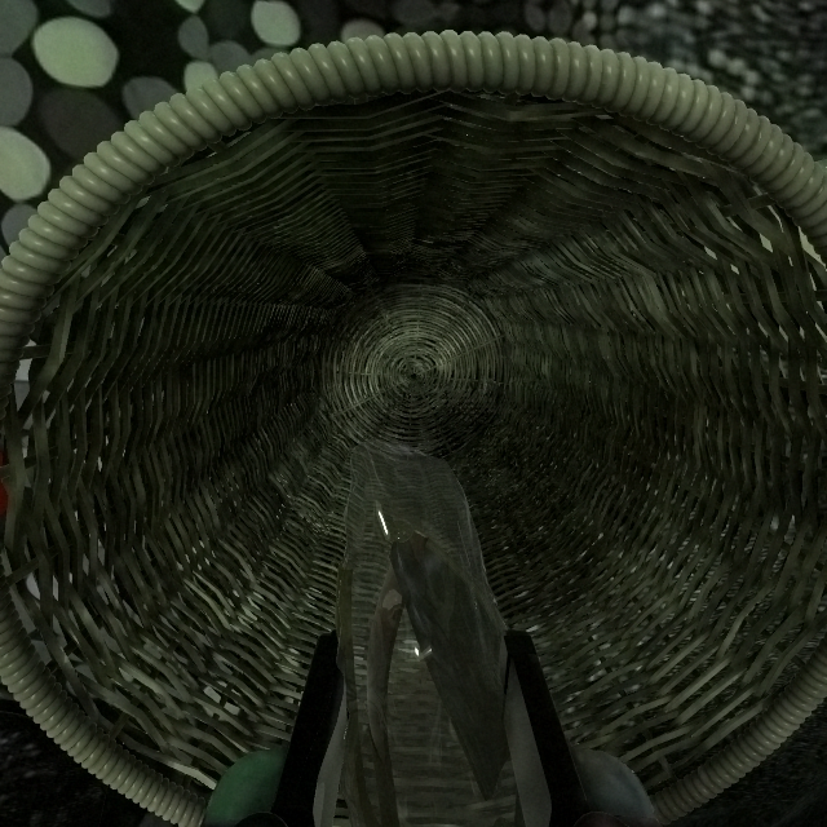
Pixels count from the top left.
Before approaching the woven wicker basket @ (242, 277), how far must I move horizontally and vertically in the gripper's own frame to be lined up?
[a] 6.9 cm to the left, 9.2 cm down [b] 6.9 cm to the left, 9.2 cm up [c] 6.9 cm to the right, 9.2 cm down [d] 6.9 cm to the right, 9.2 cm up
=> b
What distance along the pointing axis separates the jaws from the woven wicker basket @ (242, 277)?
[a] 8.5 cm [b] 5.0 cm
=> a
